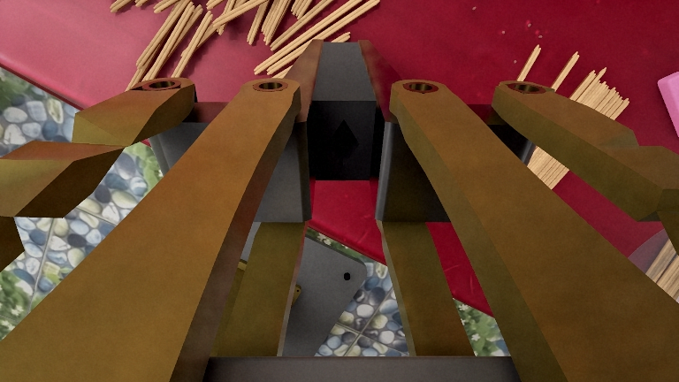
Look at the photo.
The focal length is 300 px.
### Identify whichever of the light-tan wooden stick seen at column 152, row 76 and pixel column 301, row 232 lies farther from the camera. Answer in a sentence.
The farther one is the light-tan wooden stick seen at column 152, row 76.

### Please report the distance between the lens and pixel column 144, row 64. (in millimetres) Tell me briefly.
About 135 mm from the camera.

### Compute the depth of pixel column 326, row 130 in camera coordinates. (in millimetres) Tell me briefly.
65 mm from the camera.

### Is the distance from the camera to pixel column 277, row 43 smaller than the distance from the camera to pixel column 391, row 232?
No.

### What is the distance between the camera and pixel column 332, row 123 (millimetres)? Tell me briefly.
Estimated at 65 mm.

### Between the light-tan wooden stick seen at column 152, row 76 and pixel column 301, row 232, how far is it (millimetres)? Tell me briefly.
Around 123 mm, point to point.

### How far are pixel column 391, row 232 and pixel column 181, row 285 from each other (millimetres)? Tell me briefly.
Around 48 mm.

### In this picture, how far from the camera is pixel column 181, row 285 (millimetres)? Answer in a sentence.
I'd say 18 mm.

